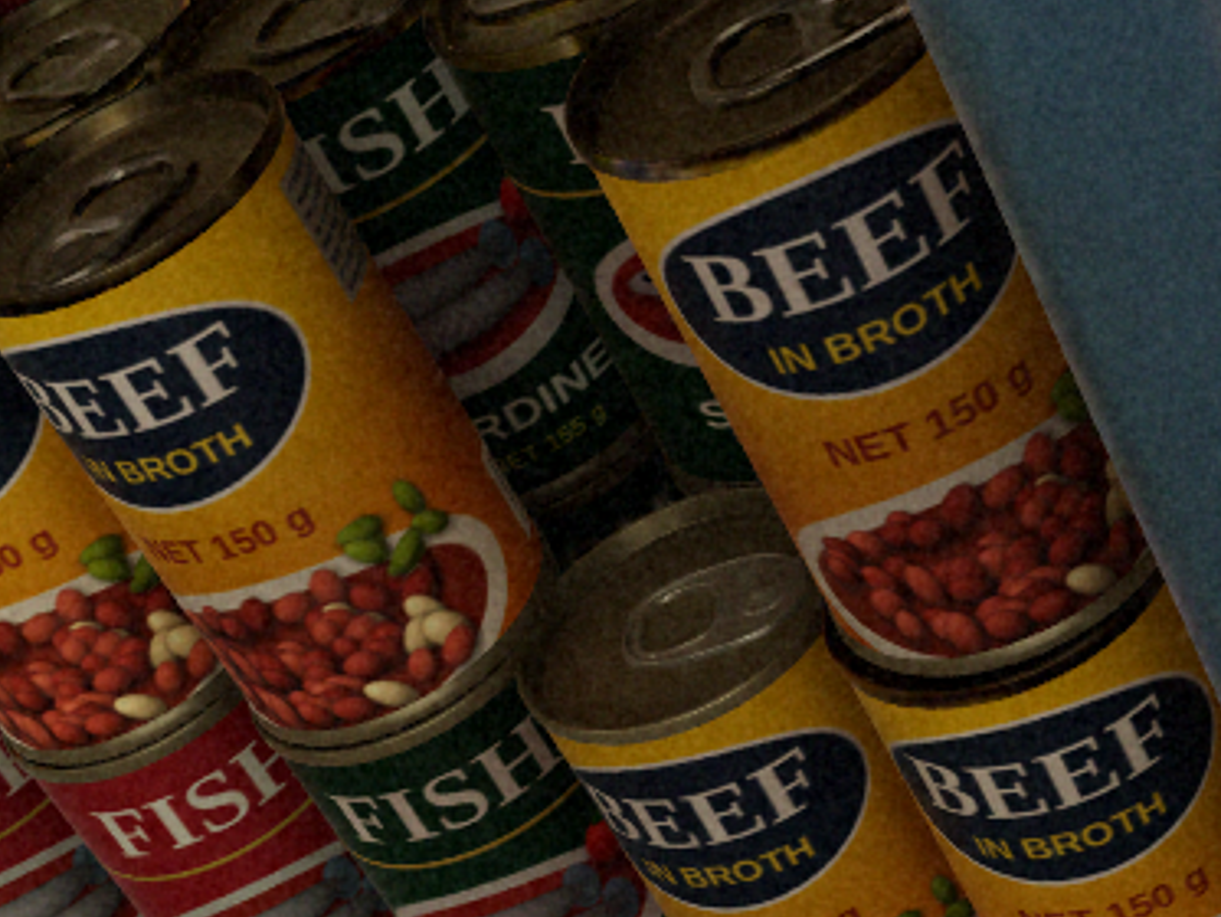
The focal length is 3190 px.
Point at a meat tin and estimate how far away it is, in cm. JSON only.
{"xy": [332, 571], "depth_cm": 45.7}
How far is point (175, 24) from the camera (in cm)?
49.6
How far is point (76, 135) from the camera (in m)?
0.465
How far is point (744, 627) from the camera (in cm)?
46.3
